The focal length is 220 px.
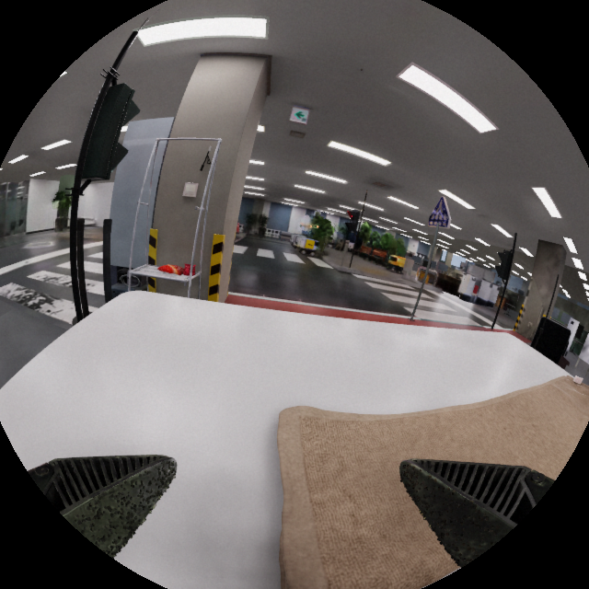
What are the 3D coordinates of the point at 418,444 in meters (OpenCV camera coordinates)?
(0.104, 0.126, 0.135)

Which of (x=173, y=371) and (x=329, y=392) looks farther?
(x=329, y=392)

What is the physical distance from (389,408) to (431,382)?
10.1 centimetres

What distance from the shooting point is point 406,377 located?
0.253 m

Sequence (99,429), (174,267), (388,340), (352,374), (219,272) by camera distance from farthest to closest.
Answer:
(219,272) > (174,267) > (388,340) > (352,374) > (99,429)

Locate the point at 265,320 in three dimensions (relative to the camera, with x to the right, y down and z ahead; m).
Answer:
(-0.046, 0.042, 0.348)

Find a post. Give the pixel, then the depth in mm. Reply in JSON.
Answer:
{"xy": [106, 223], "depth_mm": 1127}

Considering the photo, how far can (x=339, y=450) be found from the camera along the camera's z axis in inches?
5.25

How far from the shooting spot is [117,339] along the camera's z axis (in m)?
0.202

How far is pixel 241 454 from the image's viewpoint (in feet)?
0.410

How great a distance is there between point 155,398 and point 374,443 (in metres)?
0.184

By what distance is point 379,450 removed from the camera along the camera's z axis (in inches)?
5.22

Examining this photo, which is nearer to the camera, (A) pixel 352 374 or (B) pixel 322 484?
(B) pixel 322 484

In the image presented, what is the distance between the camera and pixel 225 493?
92 mm

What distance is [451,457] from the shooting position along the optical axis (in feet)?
0.382

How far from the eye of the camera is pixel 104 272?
1.226 metres

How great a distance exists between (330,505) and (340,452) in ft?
0.155

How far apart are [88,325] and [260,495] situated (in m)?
0.288

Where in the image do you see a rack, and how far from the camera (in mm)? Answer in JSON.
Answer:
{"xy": [152, 271], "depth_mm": 1495}
